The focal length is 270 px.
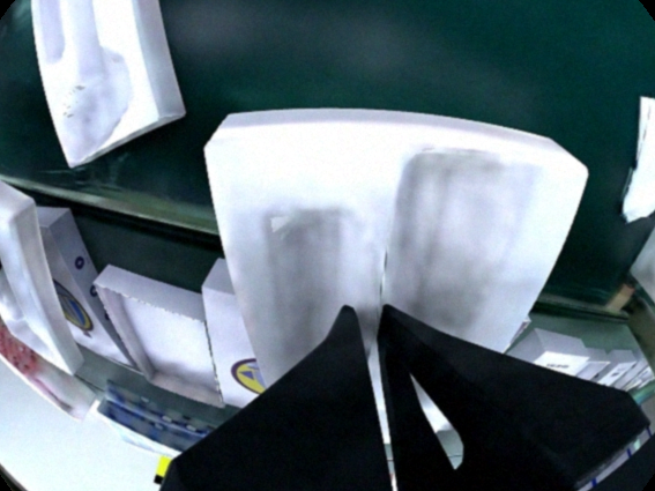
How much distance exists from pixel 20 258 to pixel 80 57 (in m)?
0.122

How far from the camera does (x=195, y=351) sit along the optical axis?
239 mm

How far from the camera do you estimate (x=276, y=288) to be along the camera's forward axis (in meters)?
0.068

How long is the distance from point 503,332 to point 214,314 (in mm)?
154

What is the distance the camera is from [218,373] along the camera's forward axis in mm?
208

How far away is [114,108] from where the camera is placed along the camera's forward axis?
11.9 centimetres

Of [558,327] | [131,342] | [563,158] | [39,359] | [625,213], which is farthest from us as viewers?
[39,359]

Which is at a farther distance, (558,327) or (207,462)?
(558,327)

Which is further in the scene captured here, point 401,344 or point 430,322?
point 430,322

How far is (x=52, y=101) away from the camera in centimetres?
9.4

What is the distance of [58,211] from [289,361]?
223 mm

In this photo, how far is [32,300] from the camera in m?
0.100

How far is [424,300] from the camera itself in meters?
0.091

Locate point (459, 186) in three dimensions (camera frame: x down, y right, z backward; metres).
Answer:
(-0.016, 0.035, -0.066)

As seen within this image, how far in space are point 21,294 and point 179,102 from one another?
0.164 m

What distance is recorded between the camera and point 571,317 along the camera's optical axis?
185mm

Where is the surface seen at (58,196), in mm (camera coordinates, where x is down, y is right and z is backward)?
(-42, -229, -150)
